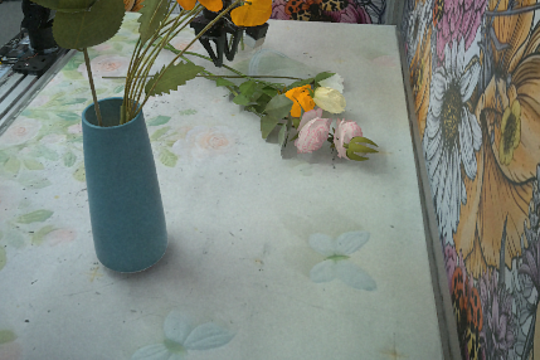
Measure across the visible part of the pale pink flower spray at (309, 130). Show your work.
Actual size ≈ 7.8 cm
Edges: (301, 153), (319, 108)
Apparent size = √((319 − 301)² + (153 − 108)²) = 48 px
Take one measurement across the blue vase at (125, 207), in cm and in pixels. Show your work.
Actual size ≈ 22.2 cm
Edges: (110, 97), (135, 271)
Apparent size = √((135 − 110)² + (271 − 97)²) = 176 px
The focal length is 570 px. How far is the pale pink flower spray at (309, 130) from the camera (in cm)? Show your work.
Distance from the camera = focal length × actual size / apparent size = 570 × 7.8 / 48 = 92.6 cm
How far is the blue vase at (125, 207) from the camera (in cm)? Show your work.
Distance from the camera = focal length × actual size / apparent size = 570 × 22.2 / 176 = 71.9 cm
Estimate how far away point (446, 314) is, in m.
0.688
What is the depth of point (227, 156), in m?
0.927
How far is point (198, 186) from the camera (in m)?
0.864
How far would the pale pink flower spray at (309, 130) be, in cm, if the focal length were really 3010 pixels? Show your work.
Distance from the camera = focal length × actual size / apparent size = 3010 × 7.8 / 48 = 489.1 cm
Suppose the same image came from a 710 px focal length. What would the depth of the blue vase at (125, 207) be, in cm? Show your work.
Distance from the camera = focal length × actual size / apparent size = 710 × 22.2 / 176 = 89.6 cm
